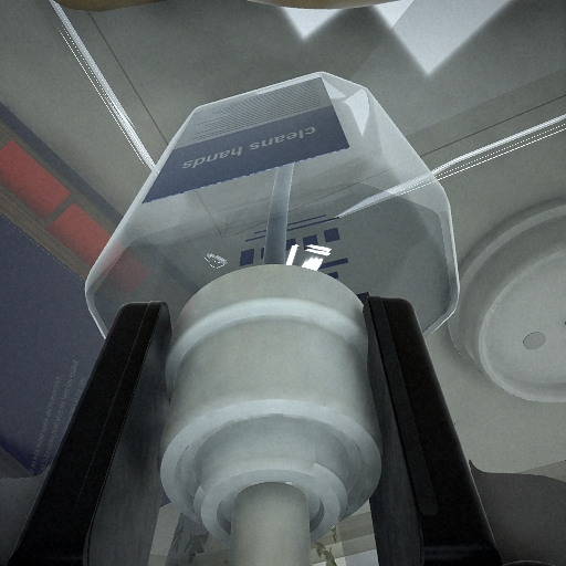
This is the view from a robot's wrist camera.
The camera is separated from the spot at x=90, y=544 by 4 centimeters.
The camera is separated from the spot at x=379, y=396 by 6 centimeters.
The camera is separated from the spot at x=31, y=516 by 5 centimeters.
